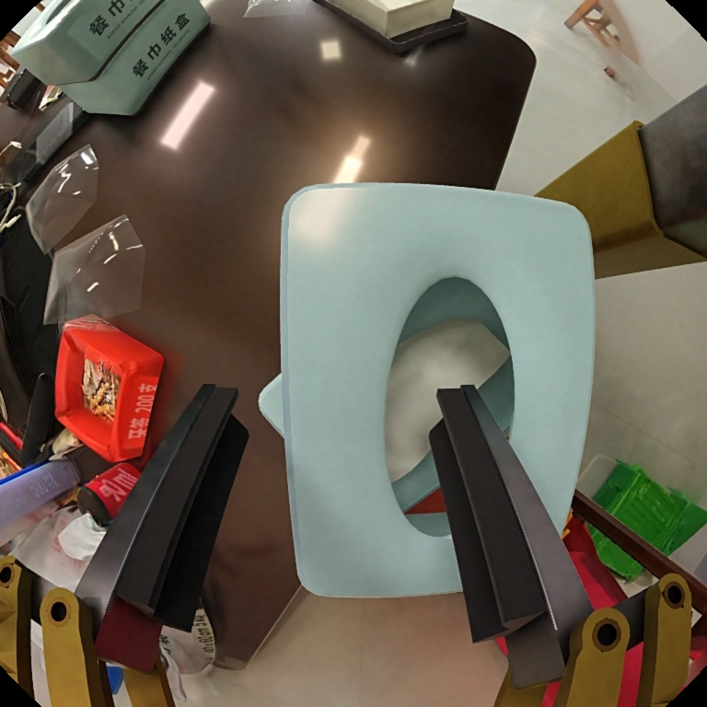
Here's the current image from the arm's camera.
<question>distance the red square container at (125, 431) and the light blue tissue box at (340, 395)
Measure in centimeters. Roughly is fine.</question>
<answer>24 cm</answer>
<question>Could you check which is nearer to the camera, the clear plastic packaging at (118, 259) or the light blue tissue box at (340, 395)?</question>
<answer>The light blue tissue box</answer>
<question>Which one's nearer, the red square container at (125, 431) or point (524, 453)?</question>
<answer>Point (524, 453)</answer>
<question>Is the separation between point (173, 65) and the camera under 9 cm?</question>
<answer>No</answer>
